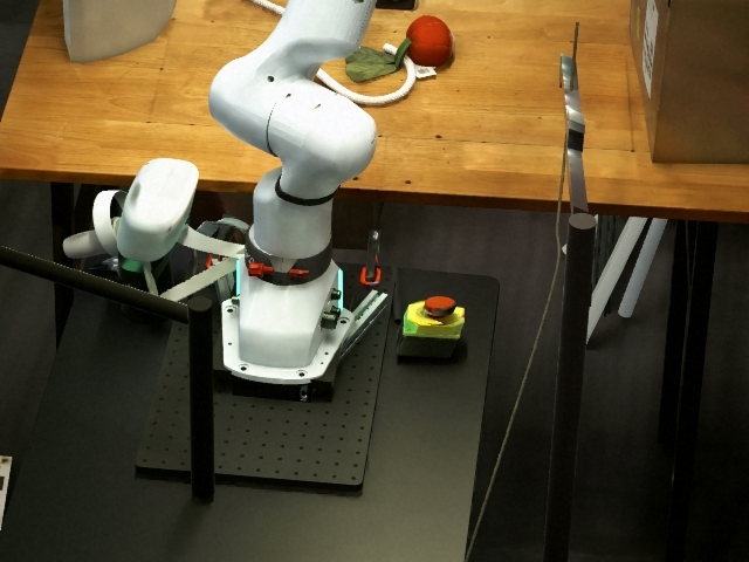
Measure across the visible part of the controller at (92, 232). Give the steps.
Actual size: about 9.5 cm
Edges: (89, 256), (99, 193)
Apparent size = sqrt((99 - 89)^2 + (256 - 193)^2) = 64 px
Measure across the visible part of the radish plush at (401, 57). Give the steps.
Actual size: about 17.6 cm
Edges: (353, 81), (451, 33)
Apparent size = sqrt((451 - 353)^2 + (81 - 33)^2) = 109 px
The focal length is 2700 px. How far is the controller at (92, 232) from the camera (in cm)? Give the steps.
Depth = focal length * actual size / apparent size = 2700 * 9.5 / 64 = 400.8 cm
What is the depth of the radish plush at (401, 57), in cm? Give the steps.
Depth = focal length * actual size / apparent size = 2700 * 17.6 / 109 = 436.0 cm
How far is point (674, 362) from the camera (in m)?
4.832
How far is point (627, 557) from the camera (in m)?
4.708
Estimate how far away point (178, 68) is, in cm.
429.7
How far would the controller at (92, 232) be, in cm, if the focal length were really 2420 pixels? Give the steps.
Depth = focal length * actual size / apparent size = 2420 * 9.5 / 64 = 359.2 cm
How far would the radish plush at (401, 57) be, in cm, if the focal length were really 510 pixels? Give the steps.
Depth = focal length * actual size / apparent size = 510 * 17.6 / 109 = 82.3 cm
